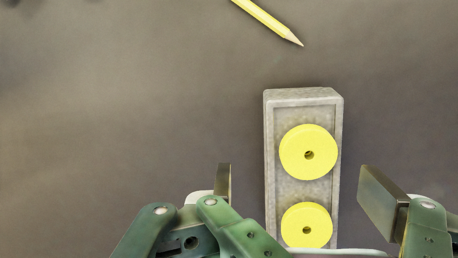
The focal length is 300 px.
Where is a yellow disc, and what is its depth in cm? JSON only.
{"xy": [319, 219], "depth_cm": 20.6}
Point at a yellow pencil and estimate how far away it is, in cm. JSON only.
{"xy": [286, 35], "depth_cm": 22.6}
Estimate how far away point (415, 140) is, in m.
0.255
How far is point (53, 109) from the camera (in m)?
0.259
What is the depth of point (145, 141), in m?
0.265
